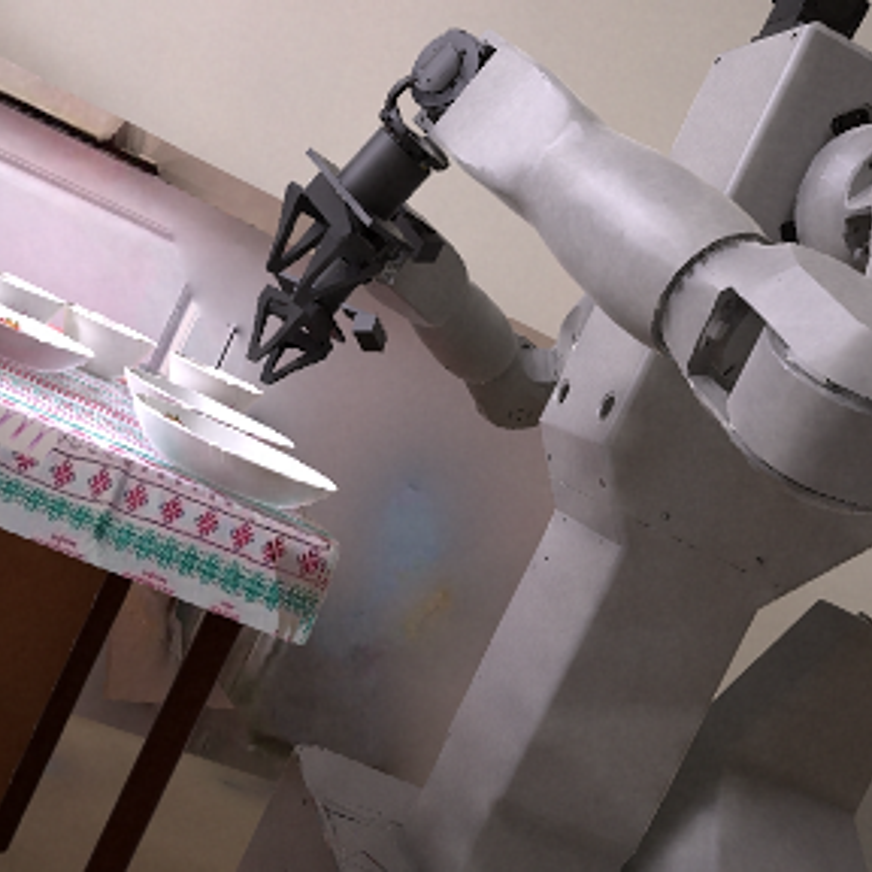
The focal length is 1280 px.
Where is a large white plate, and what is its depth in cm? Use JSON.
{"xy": [277, 485], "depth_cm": 95.2}
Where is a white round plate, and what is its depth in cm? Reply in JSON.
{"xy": [1, 343], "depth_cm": 109.7}
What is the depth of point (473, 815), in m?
1.223
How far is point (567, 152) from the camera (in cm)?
87.0
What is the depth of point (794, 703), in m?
1.277
